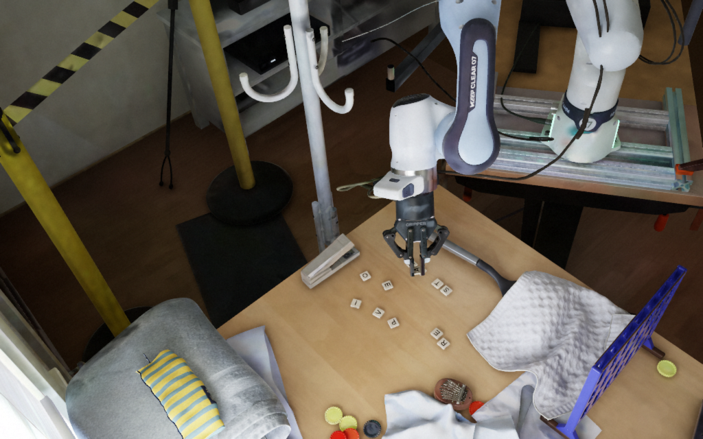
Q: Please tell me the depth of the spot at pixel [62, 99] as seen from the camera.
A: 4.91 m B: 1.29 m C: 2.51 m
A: C
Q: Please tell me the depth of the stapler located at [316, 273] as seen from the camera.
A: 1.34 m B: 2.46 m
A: A
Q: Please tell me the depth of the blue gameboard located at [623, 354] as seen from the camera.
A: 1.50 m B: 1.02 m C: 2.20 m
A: B
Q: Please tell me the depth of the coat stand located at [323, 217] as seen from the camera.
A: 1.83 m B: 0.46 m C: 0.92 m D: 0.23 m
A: A
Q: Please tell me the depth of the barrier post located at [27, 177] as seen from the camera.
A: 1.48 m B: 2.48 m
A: A
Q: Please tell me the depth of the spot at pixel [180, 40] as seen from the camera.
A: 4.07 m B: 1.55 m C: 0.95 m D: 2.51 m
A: D
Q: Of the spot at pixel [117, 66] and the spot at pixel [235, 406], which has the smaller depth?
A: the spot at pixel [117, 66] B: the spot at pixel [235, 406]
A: B
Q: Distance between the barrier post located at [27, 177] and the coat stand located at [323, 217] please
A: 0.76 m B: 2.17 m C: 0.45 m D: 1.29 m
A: A
